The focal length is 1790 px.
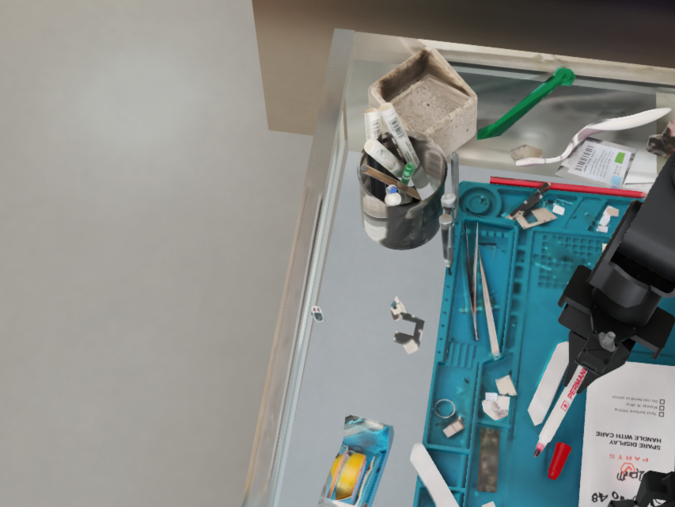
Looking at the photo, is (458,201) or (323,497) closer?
(323,497)

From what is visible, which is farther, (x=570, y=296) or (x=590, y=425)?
(x=590, y=425)

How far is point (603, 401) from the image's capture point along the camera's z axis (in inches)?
70.15

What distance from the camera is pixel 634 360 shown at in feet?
5.931

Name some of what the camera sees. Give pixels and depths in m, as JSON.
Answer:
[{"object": "long flat white strip", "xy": [428, 474], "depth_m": 1.746}, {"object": "white packet", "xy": [616, 164], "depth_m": 1.923}, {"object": "blue tape dispenser", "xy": [352, 483], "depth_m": 1.686}, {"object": "grey screwdrivers", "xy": [446, 226], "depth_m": 1.767}, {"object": "long red bar", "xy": [564, 187], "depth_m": 1.905}, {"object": "metal plate", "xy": [535, 215], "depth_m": 1.892}]

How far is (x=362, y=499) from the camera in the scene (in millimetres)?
1688

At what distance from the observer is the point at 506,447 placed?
1.767 metres

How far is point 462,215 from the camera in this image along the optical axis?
74.43 inches

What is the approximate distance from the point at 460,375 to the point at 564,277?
157mm

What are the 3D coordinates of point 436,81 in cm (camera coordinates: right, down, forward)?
(10.8, -18.7, 195.3)

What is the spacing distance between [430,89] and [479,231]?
18.3 centimetres

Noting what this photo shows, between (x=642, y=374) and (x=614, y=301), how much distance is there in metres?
0.231

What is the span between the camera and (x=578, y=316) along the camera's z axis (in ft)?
5.275

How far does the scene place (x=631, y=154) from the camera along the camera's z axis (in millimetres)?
1928

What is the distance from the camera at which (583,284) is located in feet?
5.351

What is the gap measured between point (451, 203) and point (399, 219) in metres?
0.083

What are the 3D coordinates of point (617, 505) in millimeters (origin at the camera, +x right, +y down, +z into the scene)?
(239, 215, 1529)

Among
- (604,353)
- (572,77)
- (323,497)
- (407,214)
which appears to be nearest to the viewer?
(604,353)
